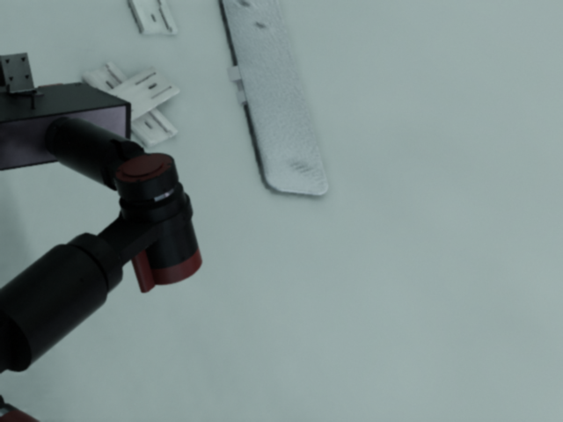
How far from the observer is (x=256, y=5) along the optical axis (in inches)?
79.44

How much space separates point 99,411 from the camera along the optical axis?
5.174 ft

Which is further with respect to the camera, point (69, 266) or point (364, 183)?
point (364, 183)

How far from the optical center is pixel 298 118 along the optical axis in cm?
192.0

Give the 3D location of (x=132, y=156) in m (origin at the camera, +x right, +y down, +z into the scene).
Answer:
(-0.122, -0.045, 1.467)

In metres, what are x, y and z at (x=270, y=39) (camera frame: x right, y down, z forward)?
(-0.012, -0.191, 1.989)

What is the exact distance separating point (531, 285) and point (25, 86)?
610 mm

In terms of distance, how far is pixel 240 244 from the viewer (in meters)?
1.776

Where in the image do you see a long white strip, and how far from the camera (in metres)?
(278,95), 1.932 metres

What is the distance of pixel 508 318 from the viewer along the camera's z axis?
1.853 metres

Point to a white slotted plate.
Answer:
(143, 8)

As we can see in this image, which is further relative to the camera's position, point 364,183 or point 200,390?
point 364,183

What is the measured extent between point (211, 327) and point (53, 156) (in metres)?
0.250

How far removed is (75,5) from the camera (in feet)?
6.279

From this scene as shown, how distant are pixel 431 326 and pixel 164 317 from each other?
11.46 inches

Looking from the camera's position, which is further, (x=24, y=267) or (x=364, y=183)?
(x=364, y=183)

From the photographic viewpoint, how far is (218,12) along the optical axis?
6.552 ft

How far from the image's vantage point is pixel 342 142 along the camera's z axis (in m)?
1.934

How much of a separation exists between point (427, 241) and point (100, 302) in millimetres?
581
